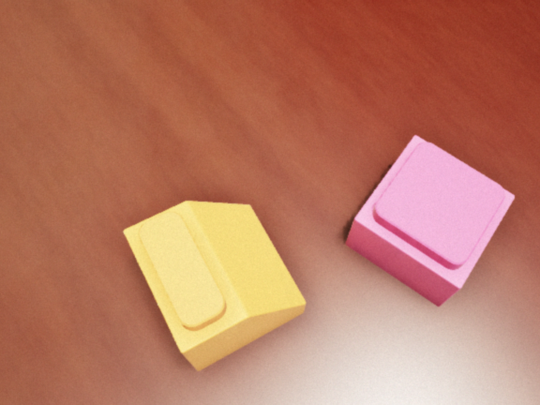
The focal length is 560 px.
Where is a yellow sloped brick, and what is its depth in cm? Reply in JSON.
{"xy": [218, 306], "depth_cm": 11.6}
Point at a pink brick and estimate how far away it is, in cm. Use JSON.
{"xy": [451, 200], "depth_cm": 14.1}
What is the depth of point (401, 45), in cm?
19.1
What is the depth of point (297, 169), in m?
0.17
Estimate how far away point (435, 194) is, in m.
0.14
